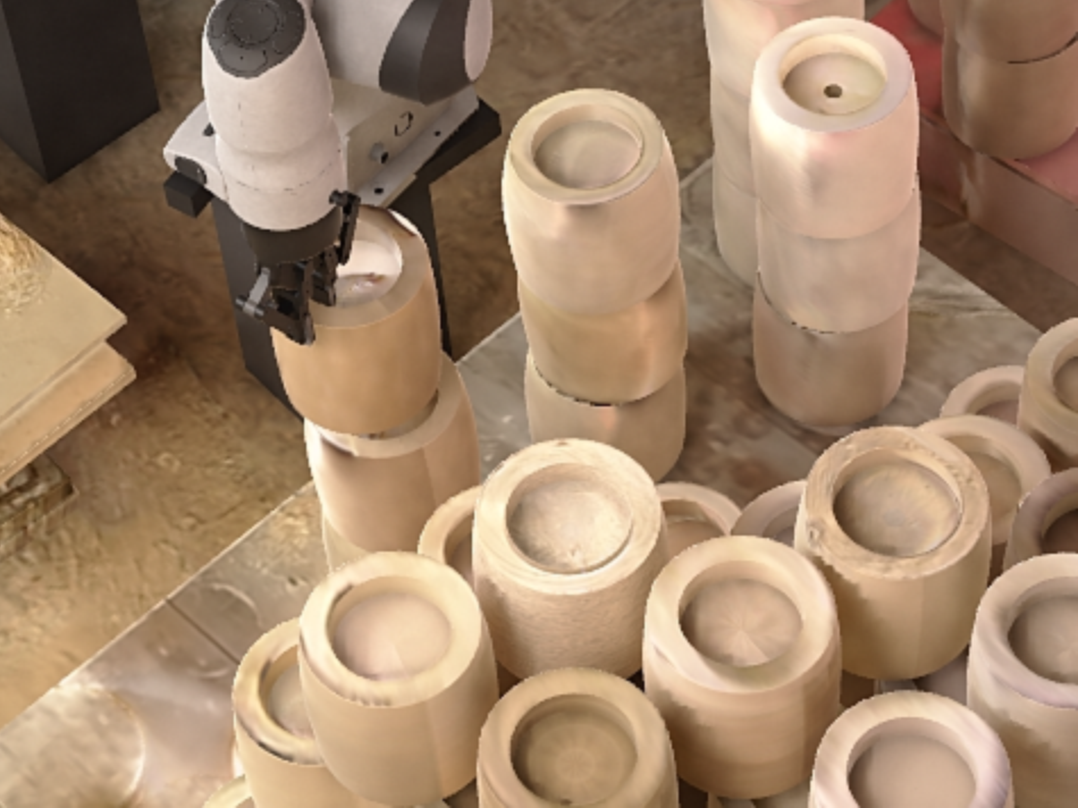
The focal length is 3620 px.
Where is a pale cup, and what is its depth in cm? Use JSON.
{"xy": [809, 123], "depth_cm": 285.7}
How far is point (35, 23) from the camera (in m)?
3.421
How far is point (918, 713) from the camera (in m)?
2.355
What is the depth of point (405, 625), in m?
2.466
